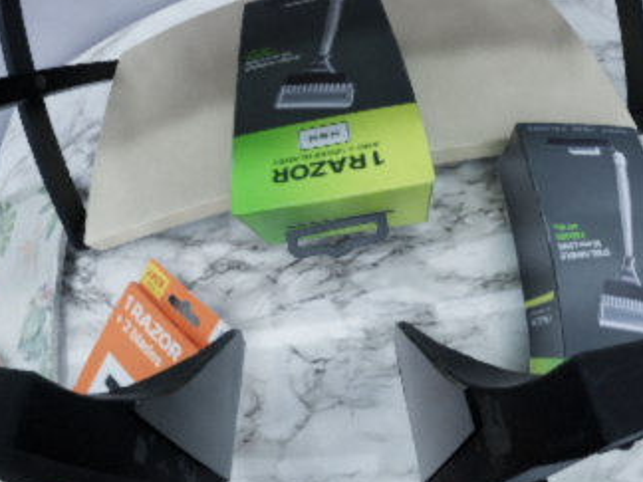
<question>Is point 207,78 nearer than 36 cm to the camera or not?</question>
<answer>yes</answer>
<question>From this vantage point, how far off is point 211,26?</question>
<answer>roughly 30.8 cm</answer>
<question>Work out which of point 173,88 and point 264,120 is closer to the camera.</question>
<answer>point 264,120</answer>
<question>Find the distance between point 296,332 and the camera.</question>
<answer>roughly 22.4 cm</answer>
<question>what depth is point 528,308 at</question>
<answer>roughly 19.0 cm</answer>
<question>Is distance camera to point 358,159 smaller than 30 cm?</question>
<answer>yes</answer>
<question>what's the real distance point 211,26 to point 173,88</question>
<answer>roughly 8.6 cm</answer>
